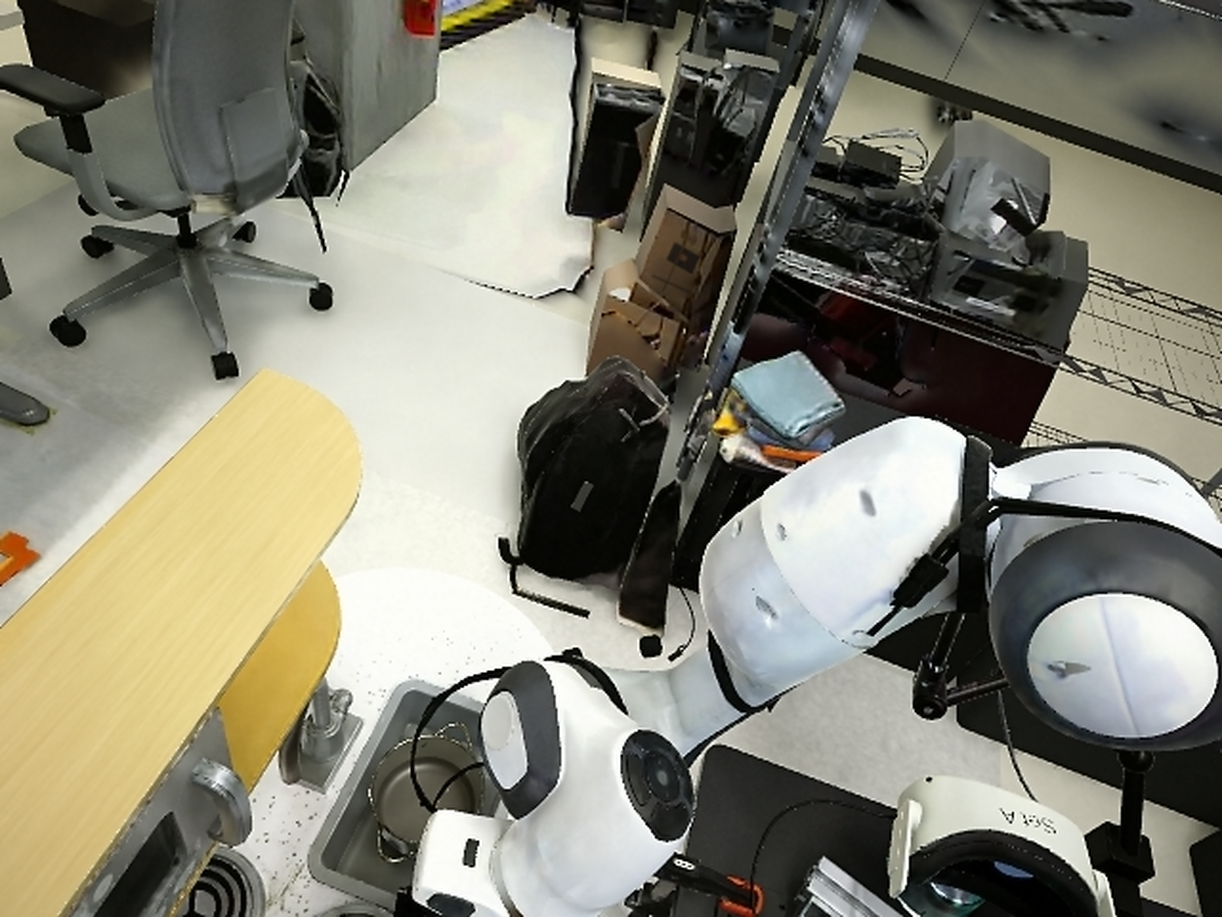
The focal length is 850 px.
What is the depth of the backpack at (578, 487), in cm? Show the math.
Real size ≈ 57.6 cm
Edge pixels: (547, 605), (614, 357)
Size in pixels = sqrt((614 - 547)^2 + (605 - 357)^2) = 257 px
Depth = focal length * real size / size in pixels = 850 * 57.6 / 257 = 190.5 cm
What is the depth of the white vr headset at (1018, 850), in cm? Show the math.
Real size ≈ 17.9 cm
Edge pixels: (891, 831), (1089, 862)
Size in pixels = sqrt((1089 - 891)^2 + (862 - 831)^2) = 200 px
Depth = focal length * real size / size in pixels = 850 * 17.9 / 200 = 76.1 cm
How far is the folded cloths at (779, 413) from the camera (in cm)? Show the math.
Real size ≈ 23.3 cm
Edge pixels: (728, 393), (836, 436)
Size in pixels = sqrt((836 - 728)^2 + (436 - 393)^2) = 116 px
Depth = focal length * real size / size in pixels = 850 * 23.3 / 116 = 170.7 cm
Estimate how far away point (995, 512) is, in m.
0.410
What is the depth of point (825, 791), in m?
0.933
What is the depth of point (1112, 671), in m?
0.352
